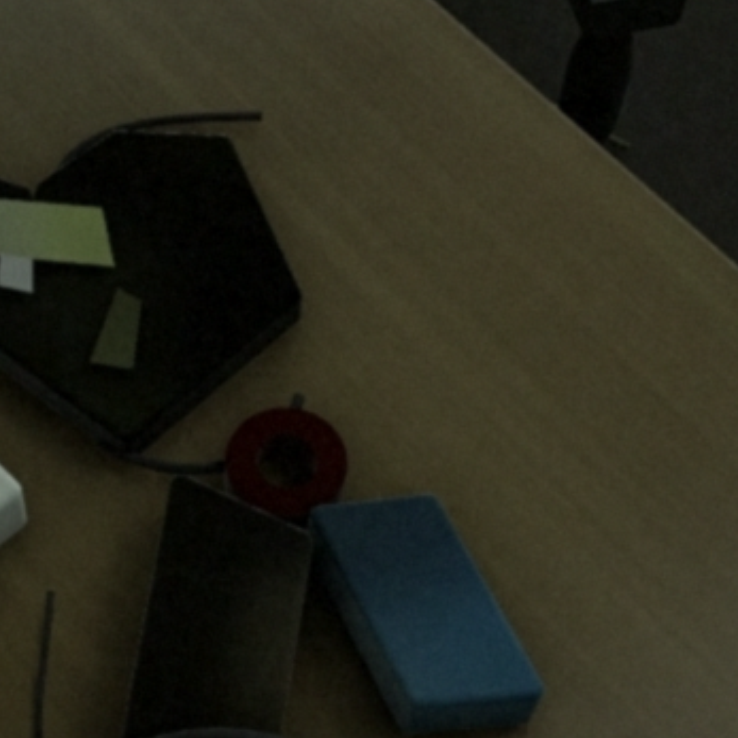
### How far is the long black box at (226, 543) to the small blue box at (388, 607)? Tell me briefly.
roughly 6.4 cm

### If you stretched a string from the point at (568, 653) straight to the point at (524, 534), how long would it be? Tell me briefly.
Around 5.2 cm, point to point.

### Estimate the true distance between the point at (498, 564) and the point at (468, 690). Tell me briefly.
Approximately 7.2 cm.

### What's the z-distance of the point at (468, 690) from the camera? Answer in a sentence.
It's about 71.2 cm away.

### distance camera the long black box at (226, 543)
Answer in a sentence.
It's roughly 73.2 cm from the lens.

